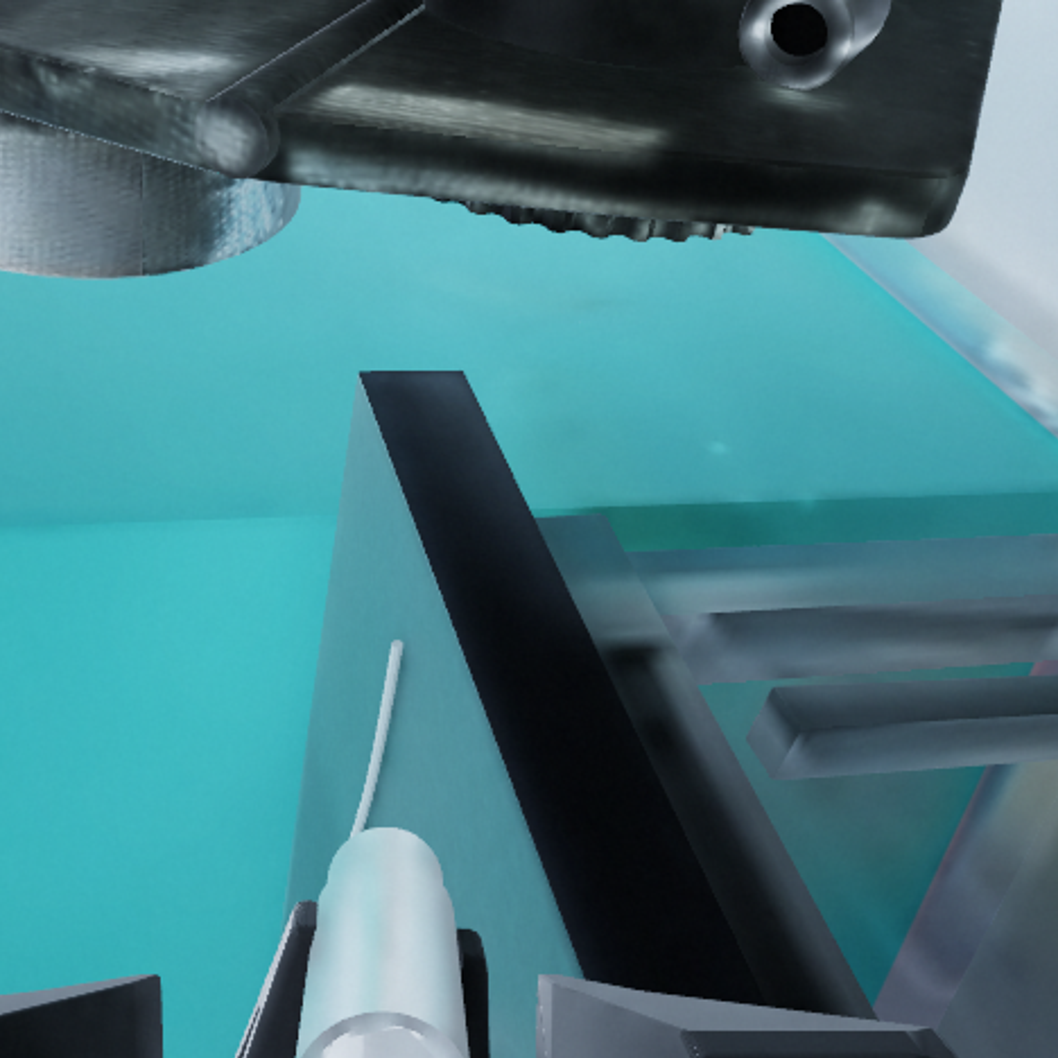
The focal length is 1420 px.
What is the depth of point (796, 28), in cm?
19.7
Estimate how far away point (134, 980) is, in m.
0.157
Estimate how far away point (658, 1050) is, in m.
0.104
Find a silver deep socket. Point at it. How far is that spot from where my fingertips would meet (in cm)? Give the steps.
Where the fingertips would meet: pixel (349, 1028), depth ~ 17.1 cm
Silver deep socket: pixel (371, 1013), depth ~ 15.7 cm
Ahead = object depth - fingertip depth = 15.7 - 17.1 = -1.4 cm
Right of the fingertips ~ 0.3 cm
Down from the fingertips ~ -0.6 cm
Total distance = sqrt(ahead**2 + right**2 + down**2) = sqrt((-1.4)**2 + 0.3**2 + (-0.6)**2) = 1.6 cm
